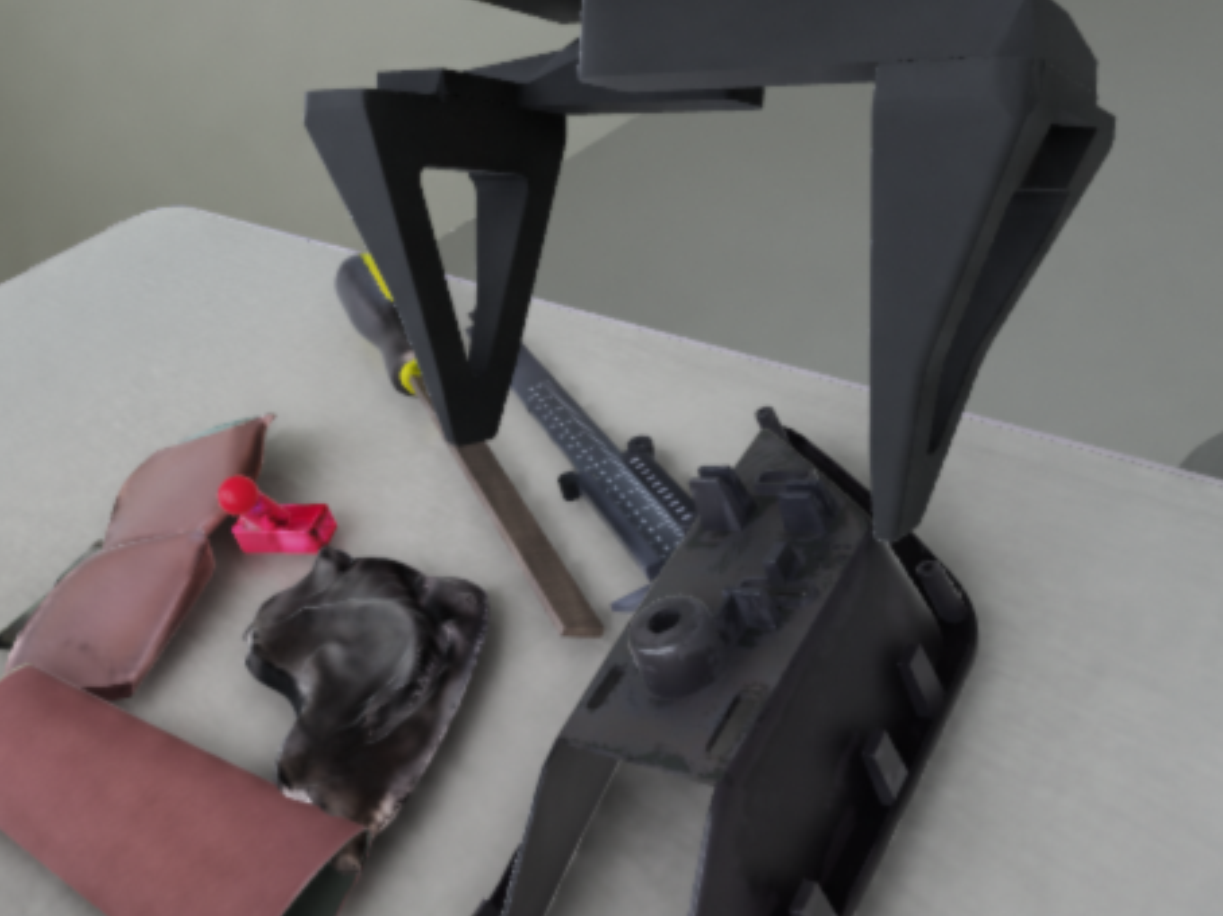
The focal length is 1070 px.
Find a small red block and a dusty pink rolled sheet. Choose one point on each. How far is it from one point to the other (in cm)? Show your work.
Small red block: at (262, 518), depth ≈ 36.5 cm
Dusty pink rolled sheet: at (222, 849), depth ≈ 25.9 cm
Gap across the image ≈ 6.4 cm
Depth gap = 36.5 − 25.9 = 10.6 cm
Distance = √(gap across the image² + depth gap²) = √(6.4² + 10.6²) = 12.4 cm
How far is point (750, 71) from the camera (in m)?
0.16
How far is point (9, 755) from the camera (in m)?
0.31
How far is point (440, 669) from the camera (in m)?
0.30
